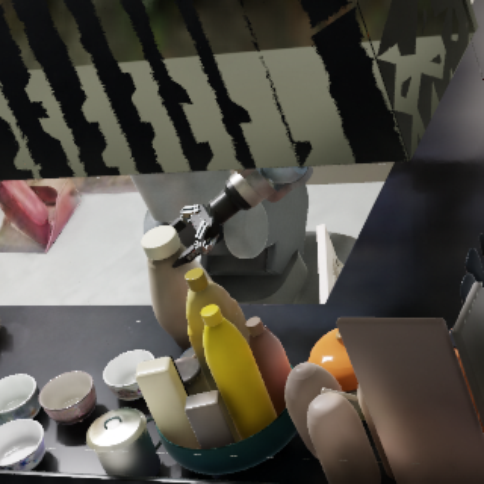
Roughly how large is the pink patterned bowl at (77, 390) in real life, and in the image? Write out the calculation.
Physical size: about 11.5 cm
Opposite edges: (50, 417), (90, 376)
Size in the image = sqrt((90 - 50)^2 + (417 - 376)^2) = 57 px
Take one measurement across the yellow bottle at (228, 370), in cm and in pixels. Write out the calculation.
Physical size: about 7.9 cm
Opposite edges: (213, 377), (255, 360)
Size in the image = sqrt((255 - 213)^2 + (377 - 360)^2) = 45 px
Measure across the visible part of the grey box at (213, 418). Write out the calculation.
Physical size: about 6.9 cm
Opposite edges: (192, 428), (228, 413)
Size in the image = sqrt((228 - 192)^2 + (428 - 413)^2) = 39 px
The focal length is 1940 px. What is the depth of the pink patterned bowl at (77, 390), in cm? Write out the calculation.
Depth = focal length * physical size / size in the image = 1940 * 11.5 / 57 = 391.4 cm
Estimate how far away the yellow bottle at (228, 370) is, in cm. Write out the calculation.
Depth = focal length * physical size / size in the image = 1940 * 7.9 / 45 = 340.6 cm
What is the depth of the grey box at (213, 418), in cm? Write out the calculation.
Depth = focal length * physical size / size in the image = 1940 * 6.9 / 39 = 343.2 cm
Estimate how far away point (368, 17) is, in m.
3.031
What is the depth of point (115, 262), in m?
5.613
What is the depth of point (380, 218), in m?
3.947
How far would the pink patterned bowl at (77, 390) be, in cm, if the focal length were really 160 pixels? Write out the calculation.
Depth = focal length * physical size / size in the image = 160 * 11.5 / 57 = 32.3 cm
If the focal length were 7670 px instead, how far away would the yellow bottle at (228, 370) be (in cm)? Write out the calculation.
Depth = focal length * physical size / size in the image = 7670 * 7.9 / 45 = 1346.5 cm
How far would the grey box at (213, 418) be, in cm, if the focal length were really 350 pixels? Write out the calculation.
Depth = focal length * physical size / size in the image = 350 * 6.9 / 39 = 61.9 cm
